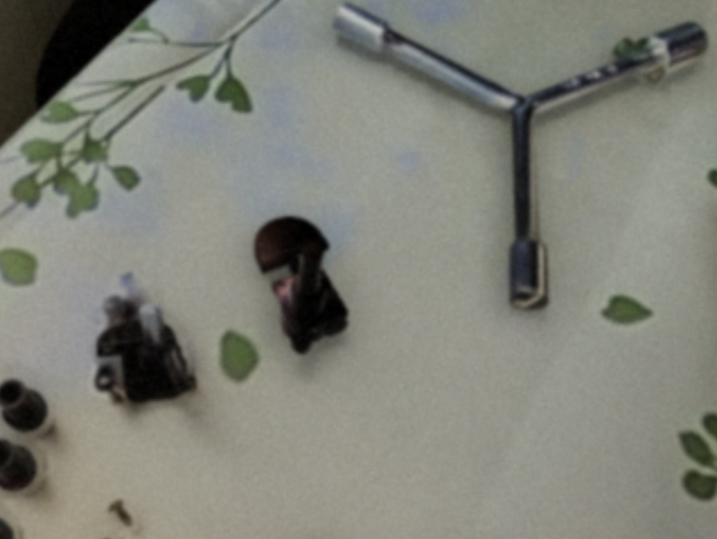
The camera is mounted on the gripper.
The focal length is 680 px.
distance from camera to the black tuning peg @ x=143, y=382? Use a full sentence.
The estimated depth of the black tuning peg @ x=143, y=382 from the camera is 16.6 centimeters.
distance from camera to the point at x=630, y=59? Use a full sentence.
The estimated depth of the point at x=630, y=59 from the camera is 25.5 centimeters.
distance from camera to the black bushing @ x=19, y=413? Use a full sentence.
The estimated depth of the black bushing @ x=19, y=413 from the camera is 15.7 centimeters.
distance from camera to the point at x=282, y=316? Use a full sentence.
The estimated depth of the point at x=282, y=316 from the camera is 18.4 centimeters.
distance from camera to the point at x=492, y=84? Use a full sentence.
The estimated depth of the point at x=492, y=84 from the camera is 24.0 centimeters.
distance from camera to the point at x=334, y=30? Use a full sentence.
The estimated depth of the point at x=334, y=30 from the camera is 25.1 centimeters.
